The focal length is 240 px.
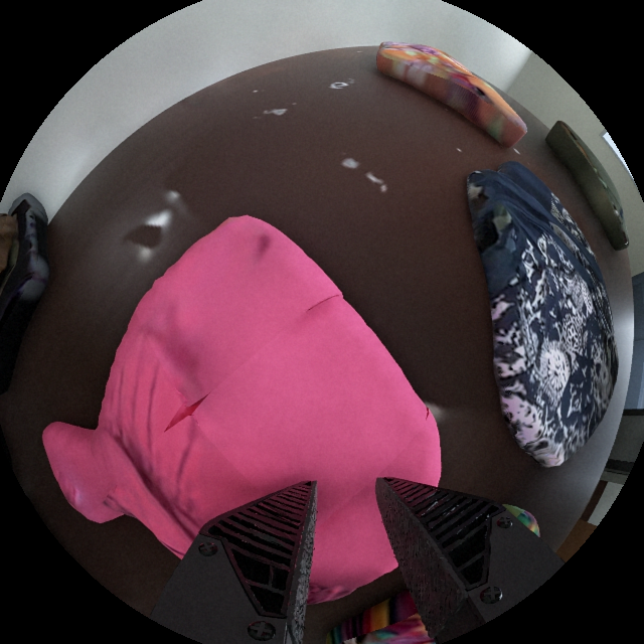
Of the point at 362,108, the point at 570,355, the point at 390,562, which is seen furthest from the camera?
the point at 362,108

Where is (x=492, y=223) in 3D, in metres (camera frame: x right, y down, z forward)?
(0.126, -0.072, 0.132)

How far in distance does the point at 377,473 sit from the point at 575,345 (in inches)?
7.31

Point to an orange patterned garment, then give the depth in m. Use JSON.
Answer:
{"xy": [473, 104], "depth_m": 0.163}

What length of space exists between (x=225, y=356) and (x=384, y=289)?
94 millimetres

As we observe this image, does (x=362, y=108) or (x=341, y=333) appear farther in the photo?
(x=362, y=108)

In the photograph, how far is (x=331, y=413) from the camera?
0.10m

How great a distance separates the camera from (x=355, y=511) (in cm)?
8.6

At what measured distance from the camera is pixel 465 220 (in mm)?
150

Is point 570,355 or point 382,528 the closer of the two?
point 382,528

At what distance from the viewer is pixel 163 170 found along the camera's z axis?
0.499ft

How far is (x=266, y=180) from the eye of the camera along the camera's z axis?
149mm

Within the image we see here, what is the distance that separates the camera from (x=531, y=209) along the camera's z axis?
133 millimetres

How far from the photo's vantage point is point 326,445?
0.302 ft

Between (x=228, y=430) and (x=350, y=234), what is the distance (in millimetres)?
127

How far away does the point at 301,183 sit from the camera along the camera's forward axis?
0.488 feet

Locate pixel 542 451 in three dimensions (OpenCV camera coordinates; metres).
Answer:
(0.167, 0.098, 0.103)

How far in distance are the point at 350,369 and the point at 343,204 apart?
109 mm
